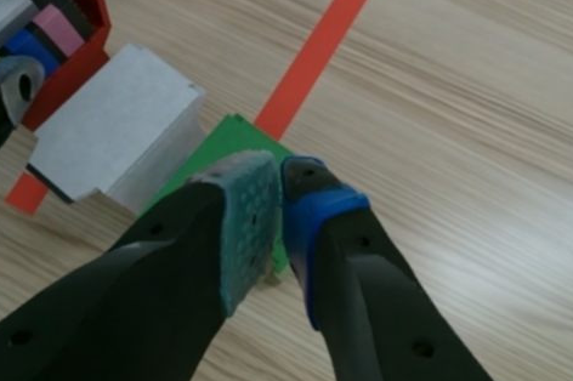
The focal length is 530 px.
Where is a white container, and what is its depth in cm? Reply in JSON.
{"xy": [146, 97], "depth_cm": 24.6}
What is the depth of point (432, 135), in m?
0.325
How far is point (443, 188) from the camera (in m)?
0.312
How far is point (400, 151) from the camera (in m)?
0.321
